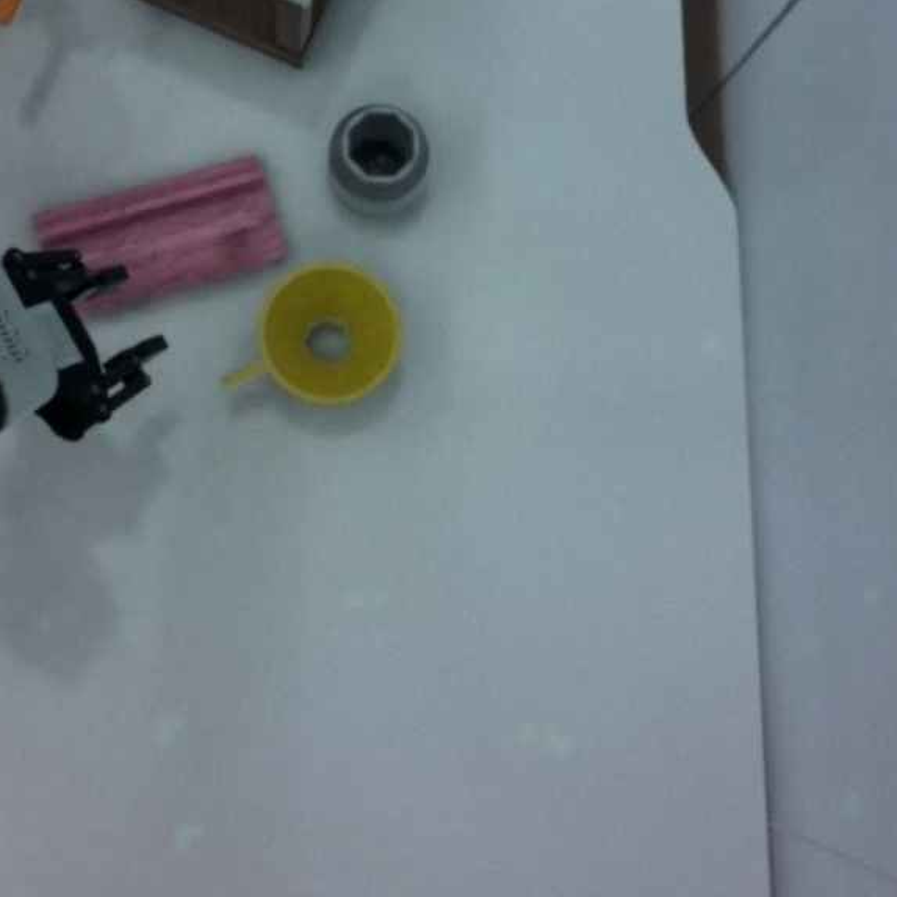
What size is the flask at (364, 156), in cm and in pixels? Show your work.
Actual size ≈ 5.2 cm
Endpoints: (328, 145), (423, 176)
Size in pixels = √((423 - 328)² + (176 - 145)²) = 100 px
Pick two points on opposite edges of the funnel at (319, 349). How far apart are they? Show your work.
Actual size ≈ 7.4 cm
Endpoints: (294, 395), (364, 270)
Size in pixels = √((364 - 294)² + (395 - 270)²) = 143 px
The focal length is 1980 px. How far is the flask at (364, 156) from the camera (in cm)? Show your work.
Distance from the camera = focal length × actual size / size in pixels = 1980 × 5.2 / 100 = 103.0 cm
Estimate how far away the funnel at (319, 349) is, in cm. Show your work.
Distance from the camera = focal length × actual size / size in pixels = 1980 × 7.4 / 143 = 102.5 cm
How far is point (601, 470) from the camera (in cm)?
104.4
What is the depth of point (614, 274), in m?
1.061
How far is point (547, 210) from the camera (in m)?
1.065
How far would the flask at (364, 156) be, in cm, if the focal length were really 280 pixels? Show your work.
Distance from the camera = focal length × actual size / size in pixels = 280 × 5.2 / 100 = 14.6 cm
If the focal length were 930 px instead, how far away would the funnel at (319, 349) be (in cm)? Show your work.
Distance from the camera = focal length × actual size / size in pixels = 930 × 7.4 / 143 = 48.1 cm
